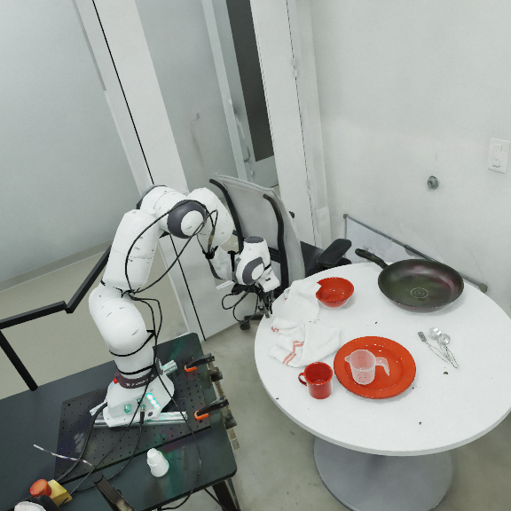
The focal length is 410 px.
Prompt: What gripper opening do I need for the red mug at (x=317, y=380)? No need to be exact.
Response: 11 cm

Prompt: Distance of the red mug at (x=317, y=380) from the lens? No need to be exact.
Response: 138 cm

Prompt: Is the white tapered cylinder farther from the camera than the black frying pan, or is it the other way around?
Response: The black frying pan

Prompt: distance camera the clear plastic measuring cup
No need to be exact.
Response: 135 cm

